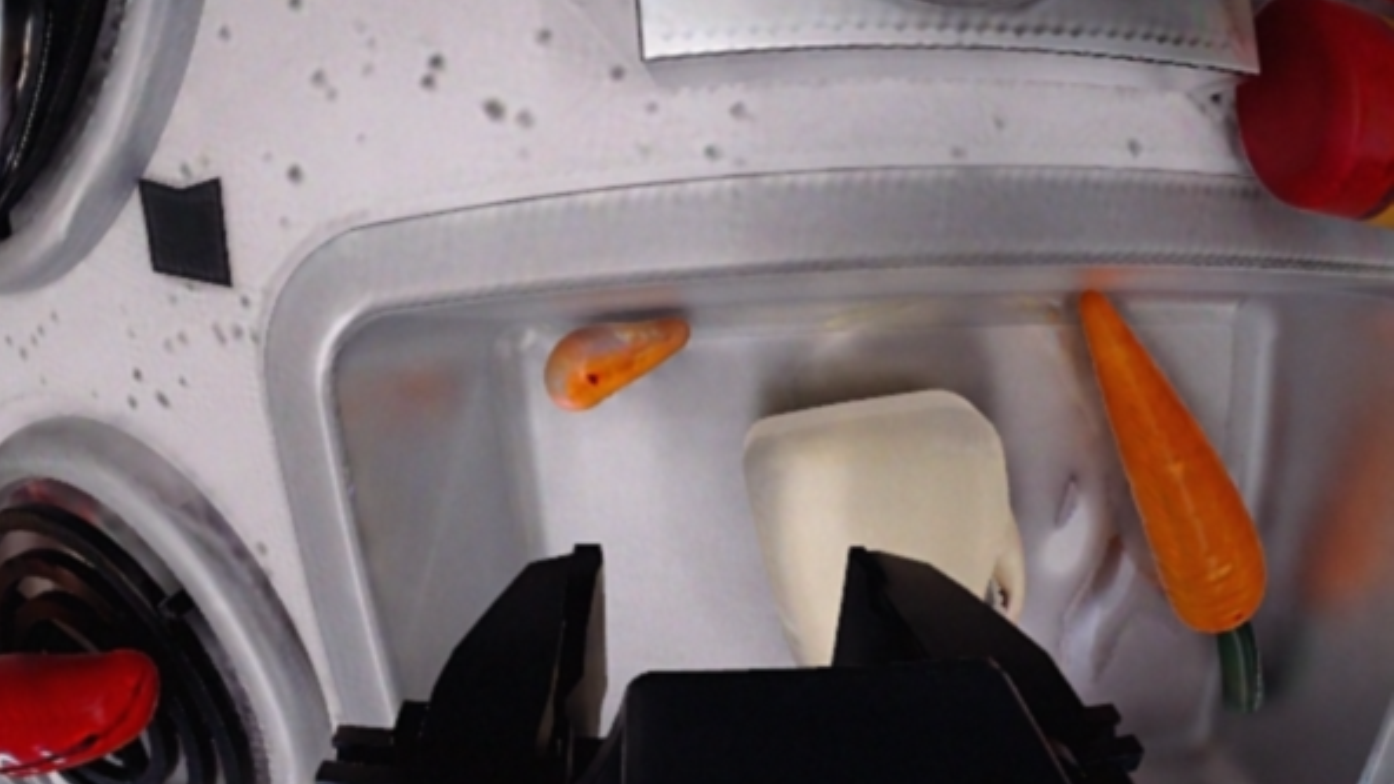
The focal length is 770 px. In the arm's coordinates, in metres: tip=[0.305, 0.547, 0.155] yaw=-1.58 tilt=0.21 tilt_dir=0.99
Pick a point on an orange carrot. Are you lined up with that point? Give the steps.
Orange carrot: pixel (1190, 552)
Spot straight below the gripper: (746, 469)
Offset right in the picture ≈ 0.112 m
Offset up in the picture ≈ -0.007 m
Picture right, in the arm's axes = (cos(yaw), sin(yaw)) = (cos(-1.58), sin(-1.58)) = (-0.009, -1.000)
Picture up, in the arm's axes = (-sin(yaw), cos(yaw)) = (1.000, -0.009)
Move = offset right * picture right + offset up * picture up = 0.112 * (-0.009, -1.000) + (-0.007) * (1.000, -0.009) = (-0.008, -0.112) m
Goal = tip + move = (0.305, 0.547) + (-0.008, -0.112) = (0.297, 0.435) m
Distance to move = sqrt((-0.008)^2 + (-0.112)^2) = 0.112 m
Lined up (within 0.02 m)? 0.112 >= 0.02, so no
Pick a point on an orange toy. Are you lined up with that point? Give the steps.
Orange toy: pixel (599, 373)
Spot straight below the gripper: (746, 469)
Offset right in the picture ≈ -0.033 m
Offset up in the picture ≈ 0.027 m
Picture right, in the arm's axes = (cos(yaw), sin(yaw)) = (cos(-1.58), sin(-1.58)) = (-0.009, -1.000)
Picture up, in the arm's axes = (-sin(yaw), cos(yaw)) = (1.000, -0.009)
Move = offset right * picture right + offset up * picture up = -0.033 * (-0.009, -1.000) + 0.027 * (1.000, -0.009) = (0.027, 0.033) m
Goal = tip + move = (0.305, 0.547) + (0.027, 0.033) = (0.332, 0.580) m
Distance to move = sqrt(0.027^2 + 0.033^2) = 0.043 m
Lined up (within 0.02 m)? 0.043 >= 0.02, so no
